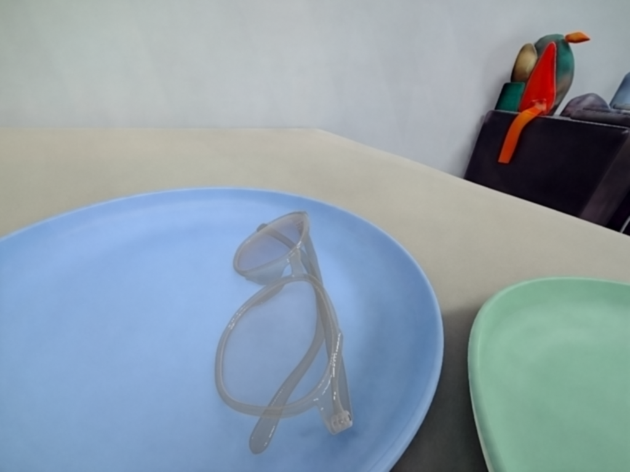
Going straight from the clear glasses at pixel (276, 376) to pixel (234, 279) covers 0.071 meters.
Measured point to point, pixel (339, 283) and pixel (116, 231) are 0.133 meters apart.
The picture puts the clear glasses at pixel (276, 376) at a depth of 0.087 meters.
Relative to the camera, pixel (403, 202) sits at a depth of 0.286 meters.
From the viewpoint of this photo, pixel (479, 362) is 0.100 meters away.
